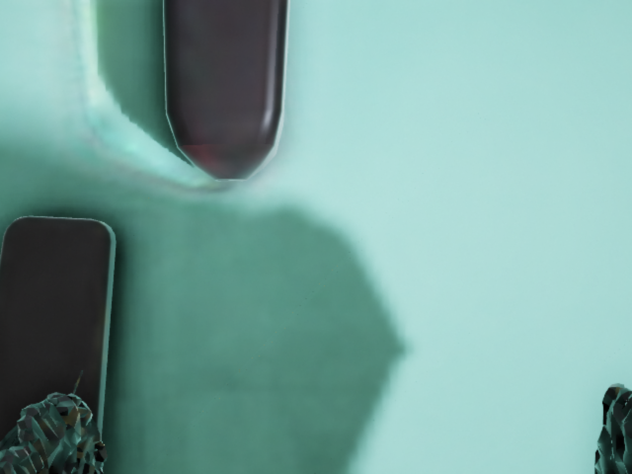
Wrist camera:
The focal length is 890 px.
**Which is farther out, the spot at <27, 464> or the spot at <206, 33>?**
Of the two, the spot at <27, 464> and the spot at <206, 33>, the farther is the spot at <206, 33>.

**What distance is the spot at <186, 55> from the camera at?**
The spot at <186, 55> lies at roughly 11.5 cm from the camera.

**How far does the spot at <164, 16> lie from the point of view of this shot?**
The depth of the spot at <164, 16> is 11.6 cm.

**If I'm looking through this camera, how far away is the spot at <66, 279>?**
The spot at <66, 279> lies at roughly 12.2 cm from the camera.

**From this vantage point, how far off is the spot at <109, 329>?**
From the lens, the spot at <109, 329> is about 12.6 cm away.

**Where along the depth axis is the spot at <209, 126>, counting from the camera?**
Seen from the camera, the spot at <209, 126> lies at a depth of 11.7 cm.

